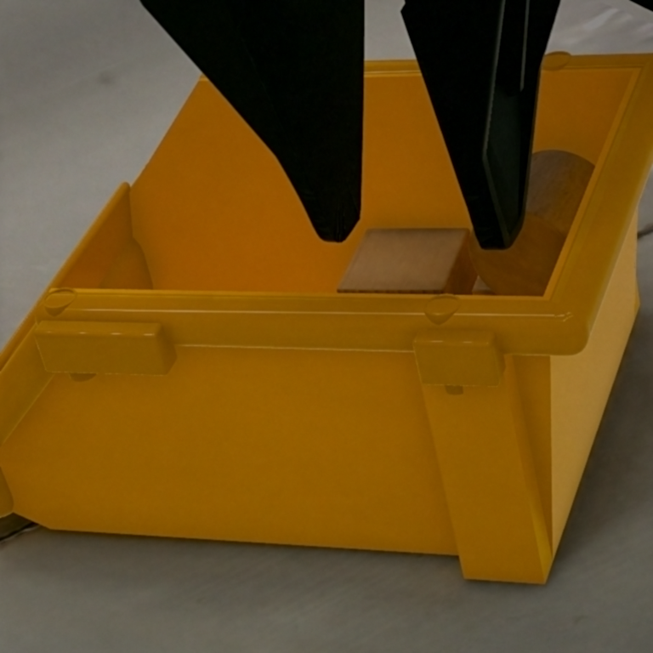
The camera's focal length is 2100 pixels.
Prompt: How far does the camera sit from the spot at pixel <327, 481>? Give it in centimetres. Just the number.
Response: 50.9

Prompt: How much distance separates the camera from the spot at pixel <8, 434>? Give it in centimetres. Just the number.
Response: 52.1

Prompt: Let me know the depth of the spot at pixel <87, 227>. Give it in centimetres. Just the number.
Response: 68.3

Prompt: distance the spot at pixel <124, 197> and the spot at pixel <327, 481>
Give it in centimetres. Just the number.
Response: 13.2

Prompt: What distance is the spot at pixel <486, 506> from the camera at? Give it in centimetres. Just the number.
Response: 48.6

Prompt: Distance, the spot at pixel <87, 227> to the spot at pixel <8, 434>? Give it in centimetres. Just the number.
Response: 17.3

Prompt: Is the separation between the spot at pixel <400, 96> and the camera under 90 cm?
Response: Yes

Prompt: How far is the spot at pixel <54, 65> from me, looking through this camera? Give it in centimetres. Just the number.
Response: 79.3

